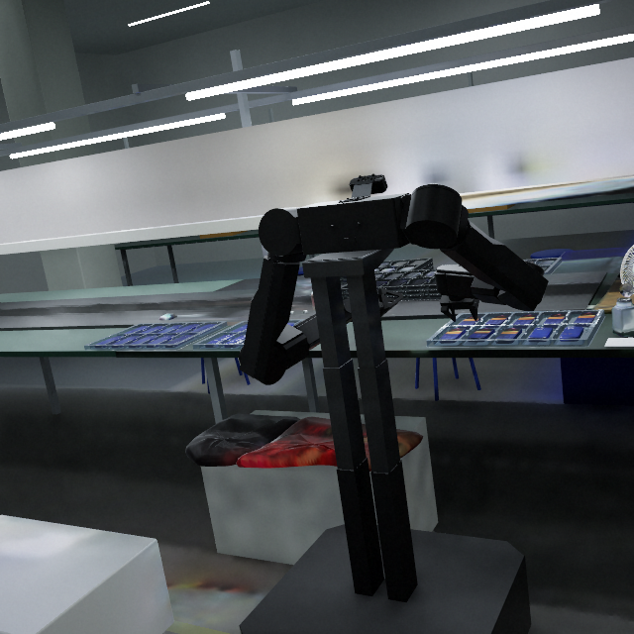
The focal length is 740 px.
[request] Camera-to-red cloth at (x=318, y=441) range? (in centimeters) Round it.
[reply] about 240 cm
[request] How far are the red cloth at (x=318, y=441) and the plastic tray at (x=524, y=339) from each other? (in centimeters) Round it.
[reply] about 74 cm
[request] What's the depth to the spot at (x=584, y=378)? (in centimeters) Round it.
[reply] about 355 cm
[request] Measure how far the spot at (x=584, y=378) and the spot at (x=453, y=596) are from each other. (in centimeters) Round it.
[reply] about 199 cm
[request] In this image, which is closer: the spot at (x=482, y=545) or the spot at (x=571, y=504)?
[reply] the spot at (x=482, y=545)
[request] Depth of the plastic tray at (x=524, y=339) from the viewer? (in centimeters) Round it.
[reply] about 212 cm
